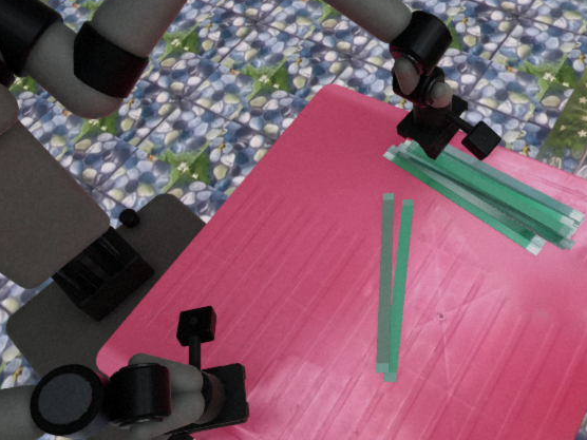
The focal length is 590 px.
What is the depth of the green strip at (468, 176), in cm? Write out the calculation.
Real span: about 29.5 cm
Edge pixels: (410, 144), (569, 232)
Apparent span = sqrt((569 - 410)^2 + (232 - 144)^2) = 182 px
Depth = focal length * real span / apparent span = 590 * 29.5 / 182 = 95.6 cm
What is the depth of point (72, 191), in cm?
87.6
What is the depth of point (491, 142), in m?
0.840
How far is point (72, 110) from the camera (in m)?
0.750
